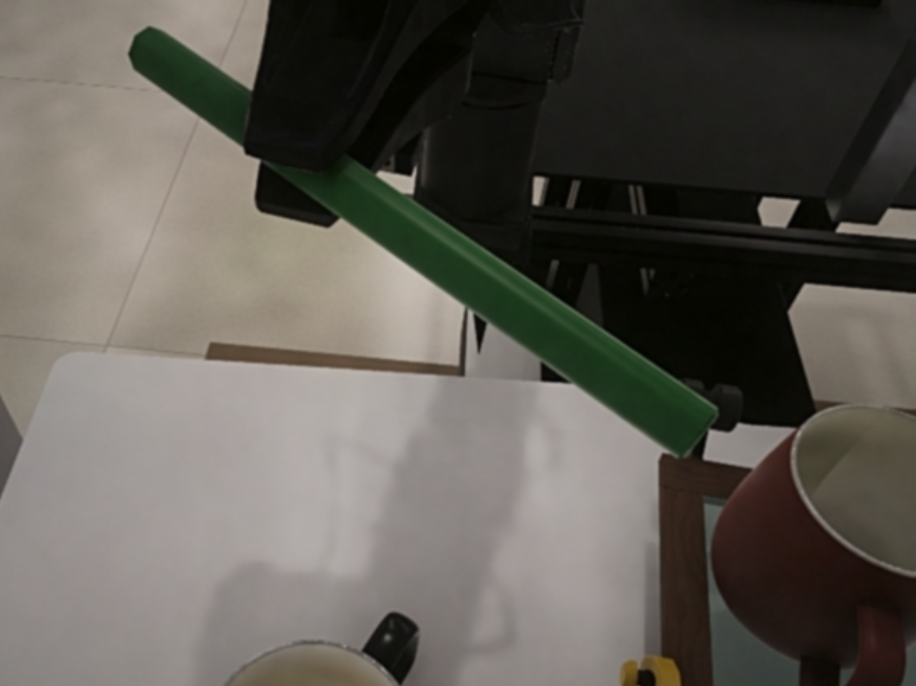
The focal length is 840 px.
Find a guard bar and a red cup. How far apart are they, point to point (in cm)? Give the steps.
Guard bar: at (595, 361), depth ≈ 17.0 cm
Red cup: at (849, 536), depth ≈ 40.0 cm
Difference in the image plane ≈ 19.4 cm
Depth difference = 40.0 - 17.0 = 23.0 cm
Straight-line distance = √(difference in the image plane² + depth difference²) = √(19.4² + 23.0²) = 30.1 cm
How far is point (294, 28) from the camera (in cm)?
20.6
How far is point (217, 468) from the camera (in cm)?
49.2
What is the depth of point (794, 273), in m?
0.652
